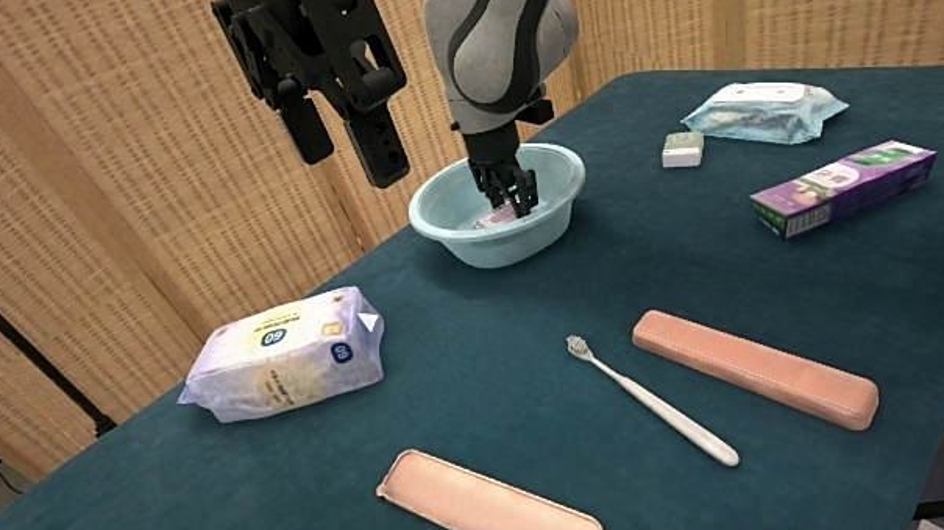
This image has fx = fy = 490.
Prompt: Please tell me the depth of the light purple tissue pack at column 291, row 373 as seen from the camera. Give it in centimetres. Answer in a sentence.
Response: I'd say 55.8 cm.

Prompt: Planning a pinch grasp on the purple toothpaste box at column 801, row 204: how wide is it in centimetres? Tell me briefly.
Response: Around 6.5 cm, I'd say.

Prompt: The light purple tissue pack at column 291, row 373 less wide than 6 cm?
Response: no

Prompt: I'd like the real length of the light purple tissue pack at column 291, row 373, please. Give it in centimetres. Answer in a sentence.
Response: It's 26.4 cm long.

Prompt: Distance from the light purple tissue pack at column 291, row 373 to the pink toothbrush case at column 696, row 343 in centimetres? Tell me briefly.
Response: Around 42.6 cm.

Prompt: camera to the purple toothpaste box at column 801, row 204 distance pls
Give it in centimetres. Tell me briefly.
Response: About 55.1 cm from the camera.

